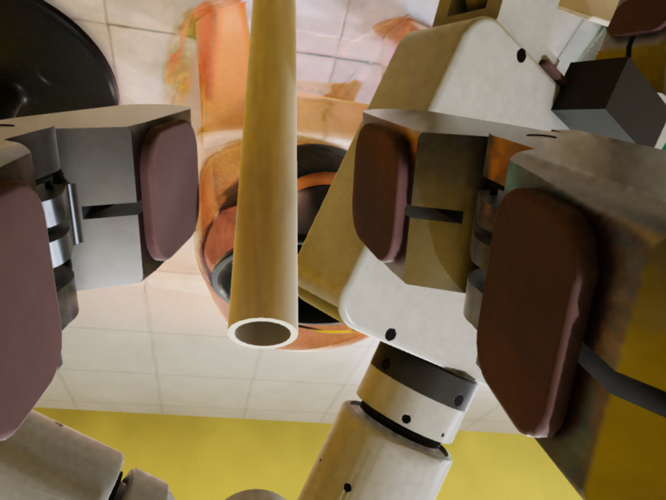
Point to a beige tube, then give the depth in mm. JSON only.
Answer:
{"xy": [275, 312], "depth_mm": 121}

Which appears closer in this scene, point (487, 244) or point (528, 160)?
point (528, 160)

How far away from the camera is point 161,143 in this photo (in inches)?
4.33

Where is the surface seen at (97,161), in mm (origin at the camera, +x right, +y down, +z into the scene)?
(-45, -17, 100)

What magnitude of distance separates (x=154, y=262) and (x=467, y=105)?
0.135 meters

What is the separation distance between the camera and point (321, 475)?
23.2 cm

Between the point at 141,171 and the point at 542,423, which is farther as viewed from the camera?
the point at 141,171

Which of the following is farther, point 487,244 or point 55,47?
point 55,47

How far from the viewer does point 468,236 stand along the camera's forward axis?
0.111 m

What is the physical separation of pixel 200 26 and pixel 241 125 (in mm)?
235

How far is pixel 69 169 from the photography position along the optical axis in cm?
9.8

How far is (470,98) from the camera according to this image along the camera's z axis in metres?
0.202

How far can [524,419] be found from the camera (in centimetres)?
6.9

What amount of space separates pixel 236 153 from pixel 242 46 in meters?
0.172

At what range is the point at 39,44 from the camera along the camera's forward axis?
899 mm

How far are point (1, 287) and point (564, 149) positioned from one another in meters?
0.079

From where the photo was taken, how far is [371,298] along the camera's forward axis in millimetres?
196

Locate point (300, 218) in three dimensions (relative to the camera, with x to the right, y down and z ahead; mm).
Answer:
(-46, -44, 735)
